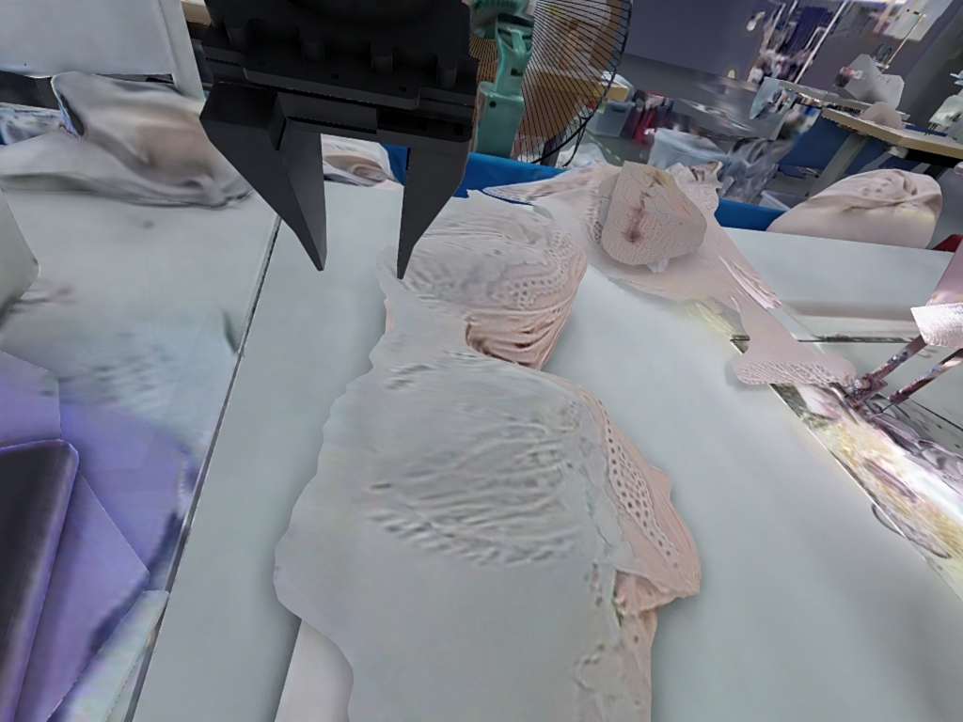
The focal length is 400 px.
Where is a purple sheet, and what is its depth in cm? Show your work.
Position in the image: (94, 590)
Edges: (45, 595), (155, 623)
Span in pixels = √((155 − 45)² + (623 − 595)²) = 114 px
Actual span ≈ 4.0 cm
Depth = focal length × actual span / span in pixels = 400 × 4.0 / 114 = 14.0 cm
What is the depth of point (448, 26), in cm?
13.0
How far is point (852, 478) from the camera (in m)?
0.268
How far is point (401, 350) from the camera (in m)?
0.213
